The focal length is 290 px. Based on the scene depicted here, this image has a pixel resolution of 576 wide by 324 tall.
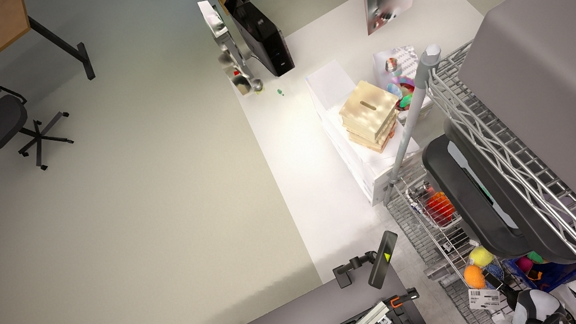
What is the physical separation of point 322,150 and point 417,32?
123.1cm

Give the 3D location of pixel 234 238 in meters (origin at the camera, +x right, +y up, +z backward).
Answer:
(-0.408, -0.579, -2.185)

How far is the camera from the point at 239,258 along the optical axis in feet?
6.979

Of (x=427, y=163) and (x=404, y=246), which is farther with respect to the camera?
(x=404, y=246)

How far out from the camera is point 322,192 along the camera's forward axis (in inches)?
83.29

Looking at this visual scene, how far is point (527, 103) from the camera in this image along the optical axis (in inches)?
15.16

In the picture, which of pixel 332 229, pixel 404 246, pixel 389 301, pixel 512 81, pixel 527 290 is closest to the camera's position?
pixel 512 81

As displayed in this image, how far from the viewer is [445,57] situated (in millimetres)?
516

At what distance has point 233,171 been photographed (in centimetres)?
236.0

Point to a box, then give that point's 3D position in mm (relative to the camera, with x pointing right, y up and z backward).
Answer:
[365,115], at (291, 177, -1081)

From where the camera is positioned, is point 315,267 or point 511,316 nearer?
point 511,316

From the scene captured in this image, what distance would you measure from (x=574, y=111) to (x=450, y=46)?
2.240 meters

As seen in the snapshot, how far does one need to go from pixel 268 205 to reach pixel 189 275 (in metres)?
0.801

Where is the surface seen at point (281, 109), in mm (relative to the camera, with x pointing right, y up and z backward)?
(-54, 438, -2419)

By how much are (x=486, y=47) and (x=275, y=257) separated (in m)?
1.901

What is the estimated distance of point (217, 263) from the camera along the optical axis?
7.084ft

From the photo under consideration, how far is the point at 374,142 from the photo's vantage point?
115.6cm

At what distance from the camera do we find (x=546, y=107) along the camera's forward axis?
1.186 ft
